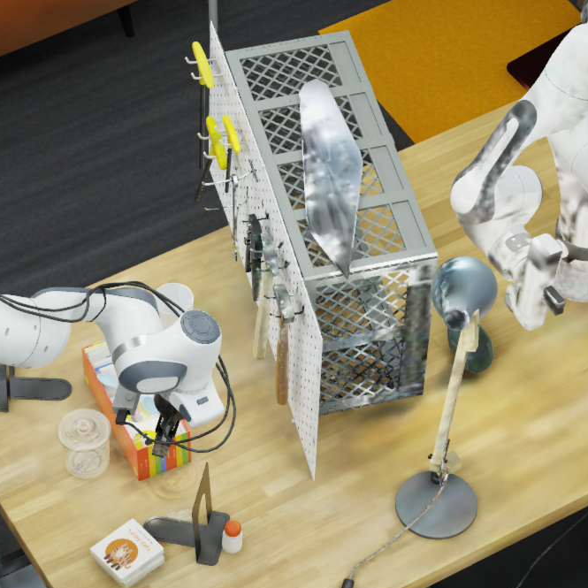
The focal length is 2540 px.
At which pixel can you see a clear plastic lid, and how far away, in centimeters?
[81, 430], 457.3 centimeters

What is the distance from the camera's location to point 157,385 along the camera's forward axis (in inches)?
164.08

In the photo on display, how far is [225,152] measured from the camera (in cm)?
493.2

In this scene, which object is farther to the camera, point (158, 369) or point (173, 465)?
point (173, 465)

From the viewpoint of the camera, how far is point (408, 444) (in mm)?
4696

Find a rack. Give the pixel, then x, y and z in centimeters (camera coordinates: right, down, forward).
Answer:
(266, 182), at (-5.0, -20.1, 459.1)

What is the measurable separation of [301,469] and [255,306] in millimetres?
399

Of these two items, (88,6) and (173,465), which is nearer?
(173,465)

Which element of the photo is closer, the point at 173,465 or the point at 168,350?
the point at 168,350

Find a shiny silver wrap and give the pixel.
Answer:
(337,159)

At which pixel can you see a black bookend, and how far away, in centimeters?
(206, 551), 453.8 centimeters

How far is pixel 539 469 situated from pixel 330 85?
85.8 centimetres

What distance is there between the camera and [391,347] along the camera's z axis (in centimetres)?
483.8

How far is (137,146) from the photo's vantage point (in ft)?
20.24

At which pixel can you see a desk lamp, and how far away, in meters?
(464, 284), 4.318 meters

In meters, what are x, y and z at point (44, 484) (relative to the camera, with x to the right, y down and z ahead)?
(-0.455, 0.347, 4.635)

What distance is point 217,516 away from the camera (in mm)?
4587

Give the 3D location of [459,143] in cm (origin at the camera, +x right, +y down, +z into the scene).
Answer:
(33.8, -30.7, 519.2)

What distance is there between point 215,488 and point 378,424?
0.33 meters

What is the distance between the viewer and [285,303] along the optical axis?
4435 mm

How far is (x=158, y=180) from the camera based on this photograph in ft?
20.00

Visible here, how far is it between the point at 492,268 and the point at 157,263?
2.154ft
